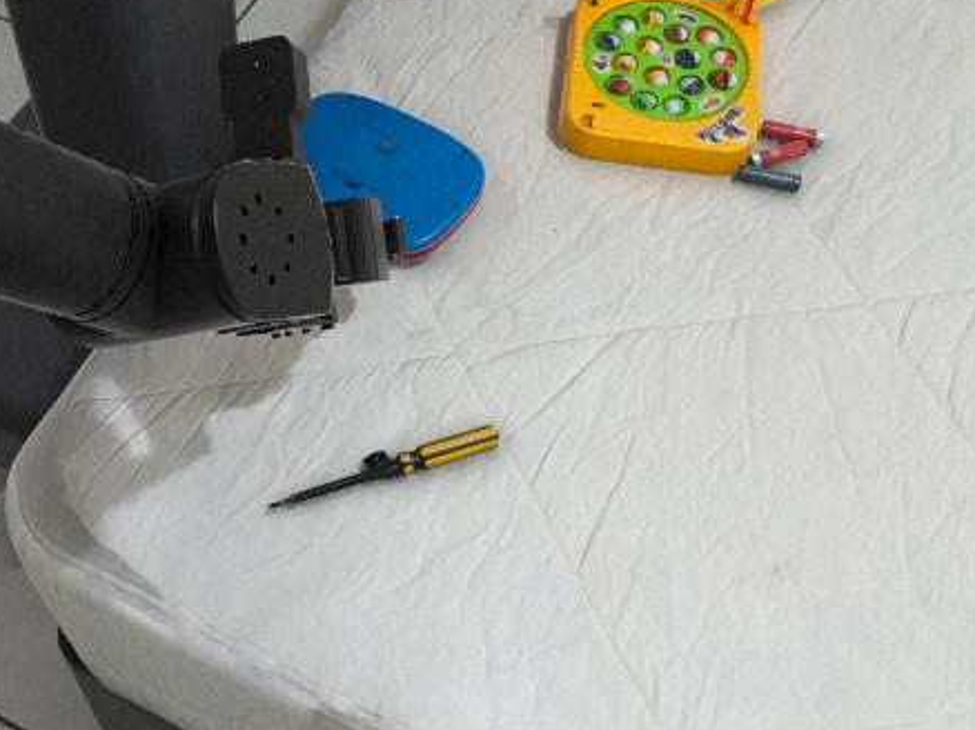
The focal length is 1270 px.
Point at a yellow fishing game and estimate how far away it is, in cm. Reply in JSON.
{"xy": [695, 150], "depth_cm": 102.6}
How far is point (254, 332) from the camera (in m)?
0.717
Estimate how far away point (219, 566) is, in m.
0.890
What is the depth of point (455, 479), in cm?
91.8
